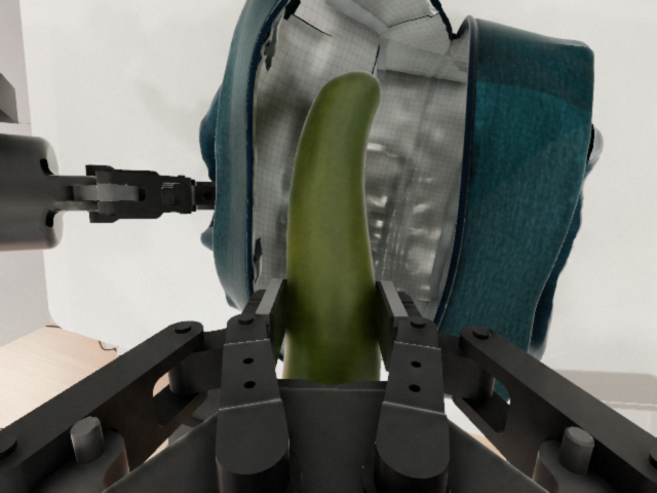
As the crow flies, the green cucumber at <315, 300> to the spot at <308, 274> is 1 cm.
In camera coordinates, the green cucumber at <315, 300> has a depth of 14 cm.
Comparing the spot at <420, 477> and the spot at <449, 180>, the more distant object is the spot at <449, 180>.
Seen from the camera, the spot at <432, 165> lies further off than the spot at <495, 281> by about 17 cm.
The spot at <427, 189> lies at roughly 32 cm from the camera.
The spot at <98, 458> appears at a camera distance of 7 cm.
